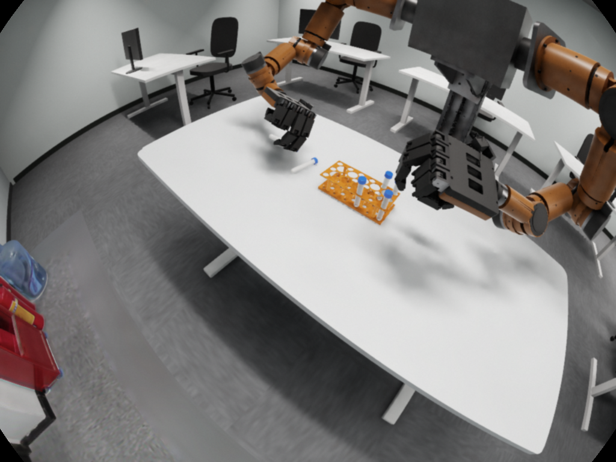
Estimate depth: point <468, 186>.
About 353 mm
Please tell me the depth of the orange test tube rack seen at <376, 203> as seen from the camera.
About 625 mm
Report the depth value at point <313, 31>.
About 771 mm
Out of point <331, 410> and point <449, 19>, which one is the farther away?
Point <331, 410>
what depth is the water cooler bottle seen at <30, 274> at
About 929 mm
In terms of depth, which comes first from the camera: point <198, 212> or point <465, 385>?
Point <465, 385>
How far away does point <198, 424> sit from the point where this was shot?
About 821 mm
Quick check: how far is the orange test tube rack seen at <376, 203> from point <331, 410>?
About 930 mm
